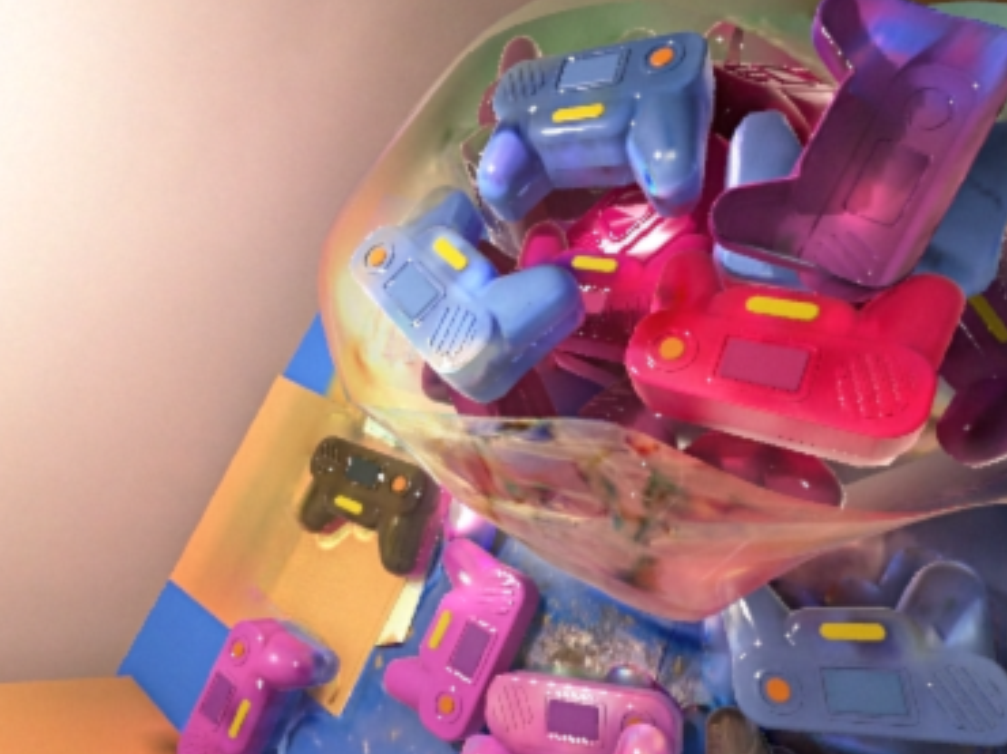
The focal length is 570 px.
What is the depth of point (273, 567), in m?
0.478
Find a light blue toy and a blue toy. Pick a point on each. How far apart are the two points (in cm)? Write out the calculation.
Light blue toy: pixel (850, 681), depth ≈ 26.1 cm
Blue toy: pixel (510, 336), depth ≈ 26.0 cm
Difference across the image ≈ 22.0 cm
Depth difference = 26.1 − 26.0 = 0.1 cm
Straight-line distance = √(difference across the image² + depth difference²) = √(22.0² + 0.1²) = 22.0 cm
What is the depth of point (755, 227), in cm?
25.0
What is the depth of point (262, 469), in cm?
52.4
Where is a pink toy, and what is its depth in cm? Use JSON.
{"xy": [809, 393], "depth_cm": 21.2}
